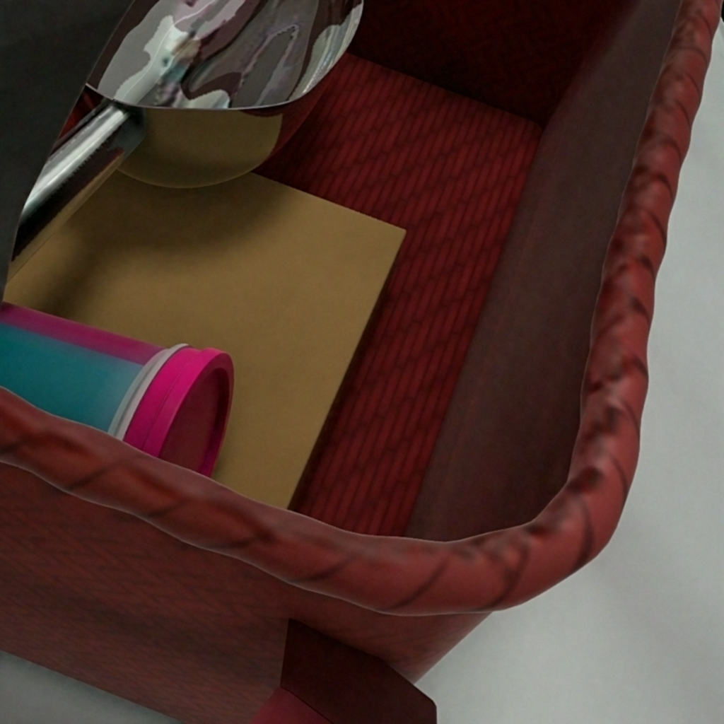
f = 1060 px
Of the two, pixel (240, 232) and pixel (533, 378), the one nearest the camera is pixel (533, 378).
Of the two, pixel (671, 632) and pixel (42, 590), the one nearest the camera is pixel (42, 590).
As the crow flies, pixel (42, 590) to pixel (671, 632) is 23 centimetres.
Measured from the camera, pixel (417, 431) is 40 centimetres away.
